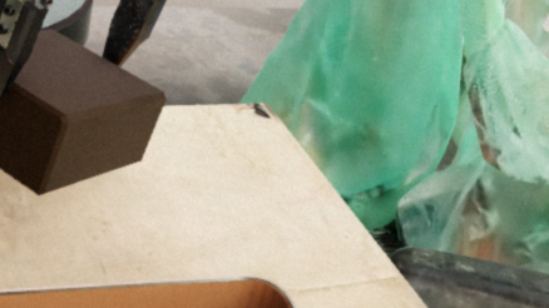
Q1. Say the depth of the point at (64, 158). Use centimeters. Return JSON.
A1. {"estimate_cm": 38.0}

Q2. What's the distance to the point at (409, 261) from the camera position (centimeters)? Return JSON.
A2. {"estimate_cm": 55.3}

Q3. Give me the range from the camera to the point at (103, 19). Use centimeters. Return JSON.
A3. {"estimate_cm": 92.2}

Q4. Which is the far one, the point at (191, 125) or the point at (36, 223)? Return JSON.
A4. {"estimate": "point at (191, 125)"}

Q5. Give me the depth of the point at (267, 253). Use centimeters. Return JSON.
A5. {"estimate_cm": 47.2}

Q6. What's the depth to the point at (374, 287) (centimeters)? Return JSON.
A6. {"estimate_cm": 47.1}

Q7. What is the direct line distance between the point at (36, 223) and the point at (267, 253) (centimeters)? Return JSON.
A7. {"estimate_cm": 13.3}

